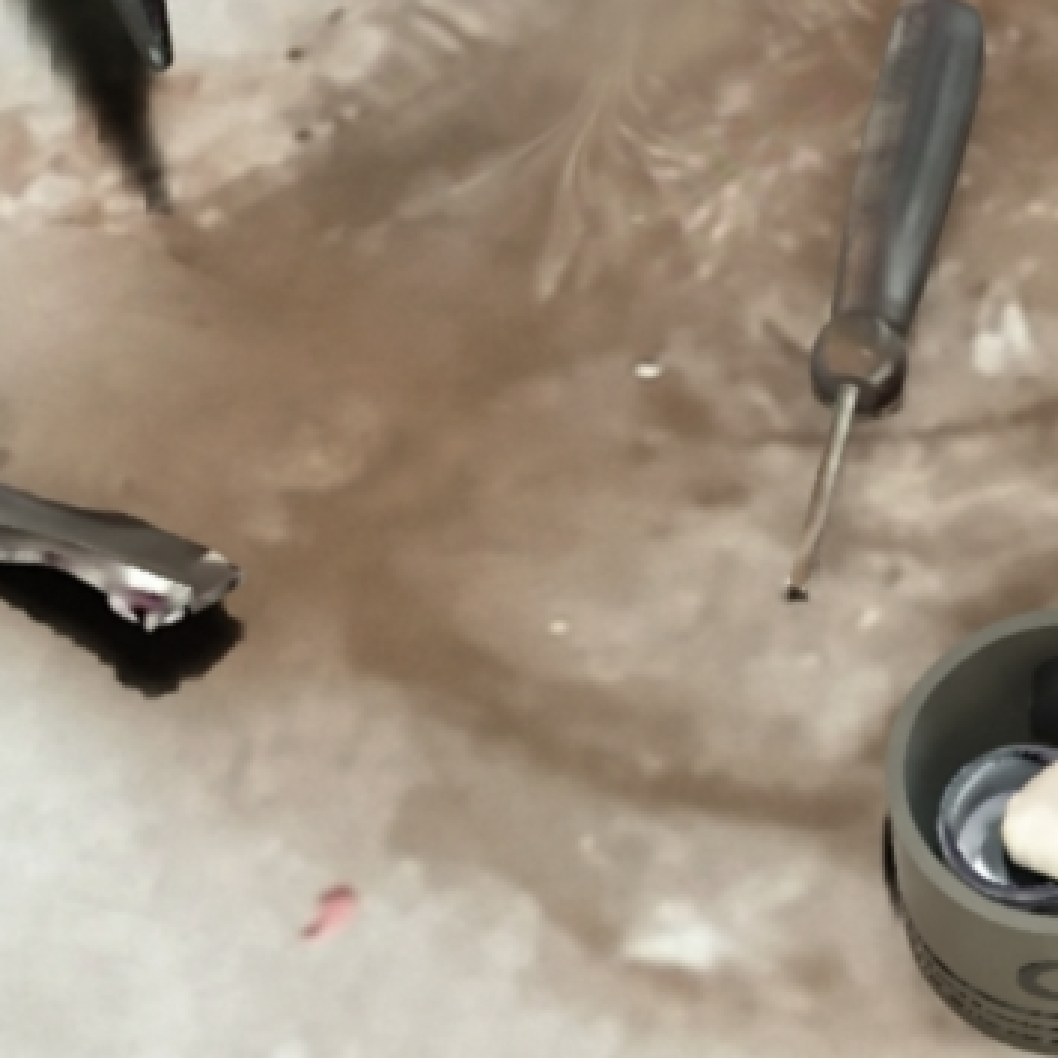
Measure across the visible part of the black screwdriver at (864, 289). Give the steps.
True size ≈ 1.7 cm
Opposite edges: (834, 282), (920, 303)
Apparent size = √((920 - 834)² + (303 - 282)²) = 89 px
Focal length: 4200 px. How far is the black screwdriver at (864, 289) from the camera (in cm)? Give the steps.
Distance = focal length × true size / apparent size = 4200 × 1.7 / 89 = 80.2 cm
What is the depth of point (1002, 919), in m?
0.68
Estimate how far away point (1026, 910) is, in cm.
71.3
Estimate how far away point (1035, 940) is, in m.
0.69
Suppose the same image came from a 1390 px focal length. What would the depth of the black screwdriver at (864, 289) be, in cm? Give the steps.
Distance = focal length × true size / apparent size = 1390 × 1.7 / 89 = 26.6 cm
